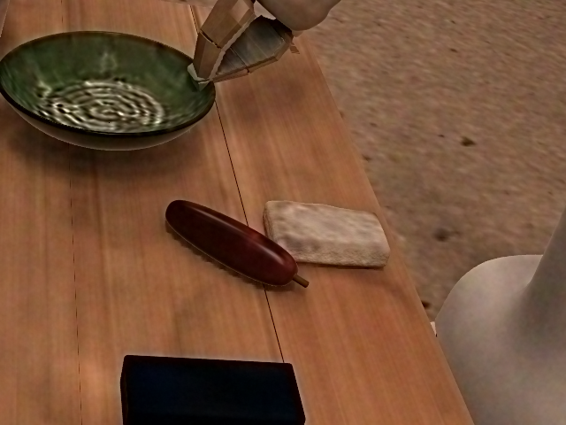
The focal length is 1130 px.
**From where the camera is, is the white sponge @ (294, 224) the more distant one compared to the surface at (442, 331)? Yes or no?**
No

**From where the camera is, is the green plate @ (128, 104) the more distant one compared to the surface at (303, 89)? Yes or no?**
No

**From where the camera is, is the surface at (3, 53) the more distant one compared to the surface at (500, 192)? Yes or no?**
No

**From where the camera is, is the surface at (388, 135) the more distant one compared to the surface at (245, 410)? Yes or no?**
Yes

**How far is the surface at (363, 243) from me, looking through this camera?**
Approx. 39.7 inches

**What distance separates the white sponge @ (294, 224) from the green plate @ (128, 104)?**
Approx. 8.5 inches

